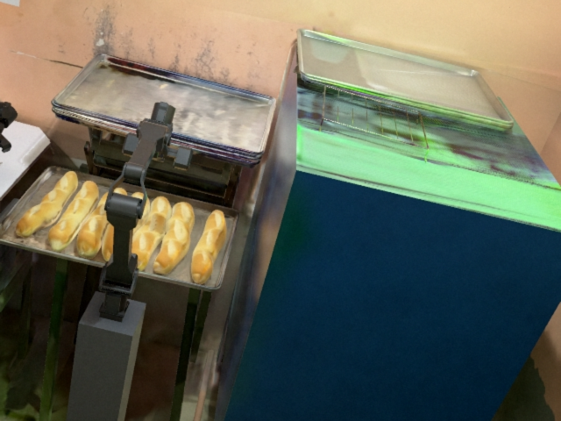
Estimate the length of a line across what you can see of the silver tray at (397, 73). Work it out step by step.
Physical span ≈ 66.2 cm
Endpoints: (298, 50), (497, 98)
Span in the image = √((497 - 298)² + (98 - 50)²) = 205 px
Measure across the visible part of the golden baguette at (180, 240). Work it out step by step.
Physical span ≈ 7.9 cm
Endpoints: (164, 235), (190, 243)
Span in the image = √((190 - 164)² + (243 - 235)²) = 27 px
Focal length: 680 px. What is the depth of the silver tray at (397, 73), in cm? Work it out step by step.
Distance from the camera = focal length × physical span / span in the image = 680 × 66.2 / 205 = 219.6 cm
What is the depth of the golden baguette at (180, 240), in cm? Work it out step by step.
Distance from the camera = focal length × physical span / span in the image = 680 × 7.9 / 27 = 199.0 cm
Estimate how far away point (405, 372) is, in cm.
181.6
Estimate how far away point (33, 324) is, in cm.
291.9
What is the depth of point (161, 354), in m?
2.958
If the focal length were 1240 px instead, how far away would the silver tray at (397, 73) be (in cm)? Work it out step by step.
Distance from the camera = focal length × physical span / span in the image = 1240 × 66.2 / 205 = 400.4 cm
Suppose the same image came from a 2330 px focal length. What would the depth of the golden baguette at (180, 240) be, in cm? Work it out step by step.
Distance from the camera = focal length × physical span / span in the image = 2330 × 7.9 / 27 = 681.7 cm
